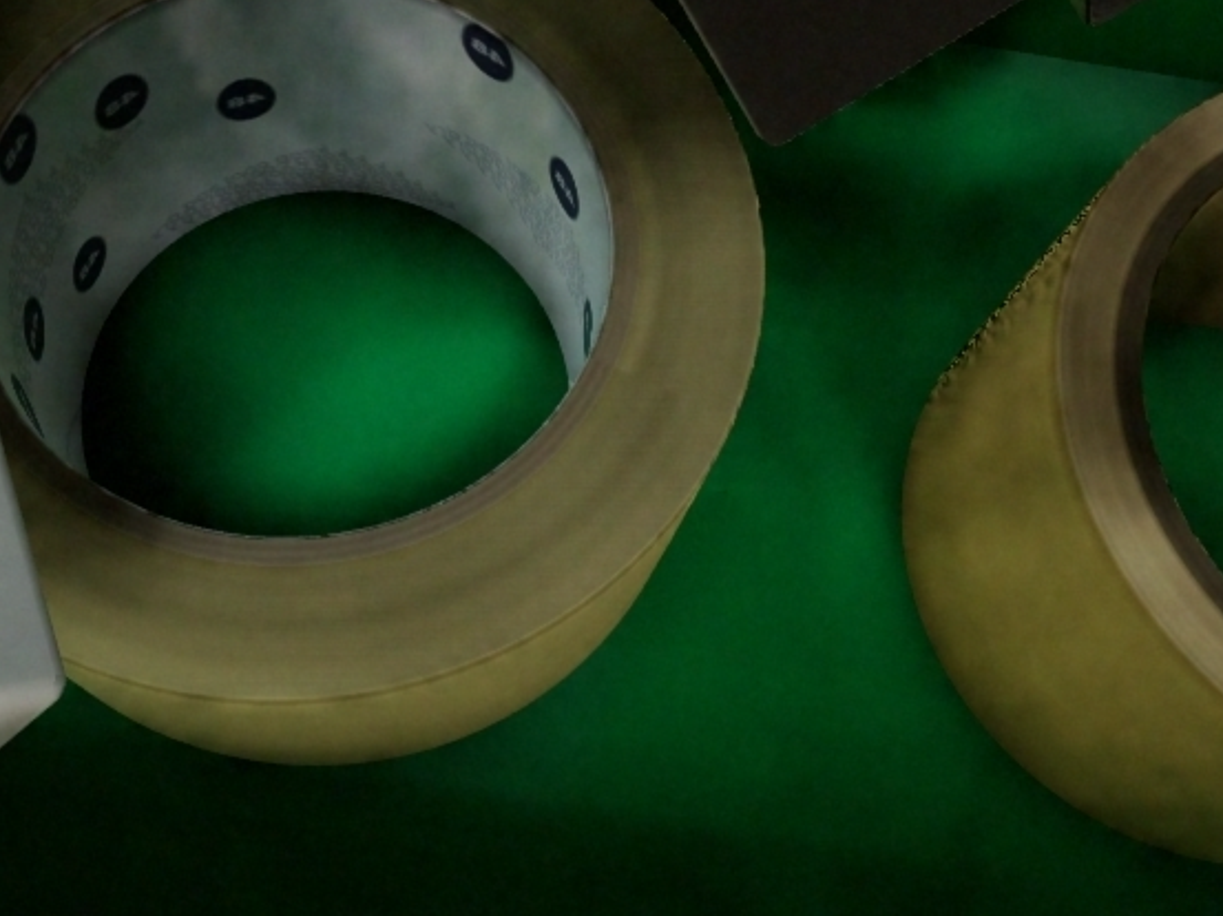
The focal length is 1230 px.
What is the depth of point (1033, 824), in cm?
17.8
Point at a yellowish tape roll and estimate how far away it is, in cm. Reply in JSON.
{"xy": [1208, 733], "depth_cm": 13.9}
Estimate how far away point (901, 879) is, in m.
0.175
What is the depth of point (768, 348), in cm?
19.7
